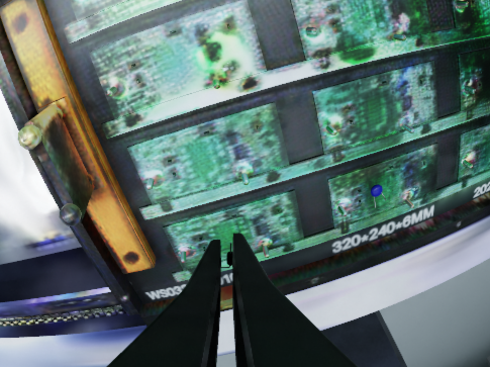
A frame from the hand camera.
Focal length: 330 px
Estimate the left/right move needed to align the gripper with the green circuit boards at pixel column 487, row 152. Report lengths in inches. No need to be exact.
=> Something like 6 in right.
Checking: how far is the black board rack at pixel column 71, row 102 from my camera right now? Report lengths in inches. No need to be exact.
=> 5 in from the camera.
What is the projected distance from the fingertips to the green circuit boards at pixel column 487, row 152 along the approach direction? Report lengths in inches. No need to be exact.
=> Roughly 2 in ahead of the tips.
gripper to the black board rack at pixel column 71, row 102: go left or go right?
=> left
